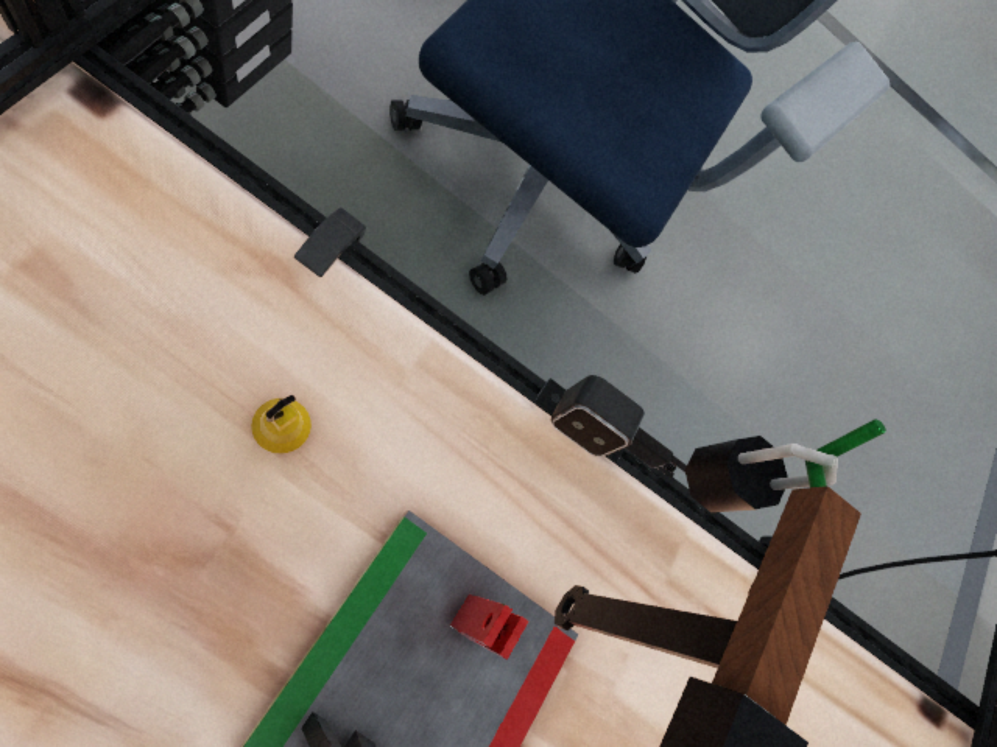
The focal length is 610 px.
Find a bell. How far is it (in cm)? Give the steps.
Pixel: (290, 430)
Edge pixels: (260, 446), (301, 404)
Span in pixels = sqrt((301 - 260)^2 + (446 - 404)^2) = 59 px
Actual span: about 3.5 cm
Distance = focal length * actual span / span in pixels = 610 * 3.5 / 59 = 36.2 cm
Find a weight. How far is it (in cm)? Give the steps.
Pixel: (734, 487)
Edge pixels: (756, 436), (768, 507)
Span in pixels = sqrt((768 - 756)^2 + (507 - 436)^2) = 72 px
Actual span: about 2.6 cm
Distance = focal length * actual span / span in pixels = 610 * 2.6 / 72 = 22.0 cm
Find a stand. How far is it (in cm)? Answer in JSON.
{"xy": [443, 677], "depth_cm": 37.0}
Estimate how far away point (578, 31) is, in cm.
106.2
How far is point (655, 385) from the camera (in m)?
1.485
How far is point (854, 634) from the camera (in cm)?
49.2
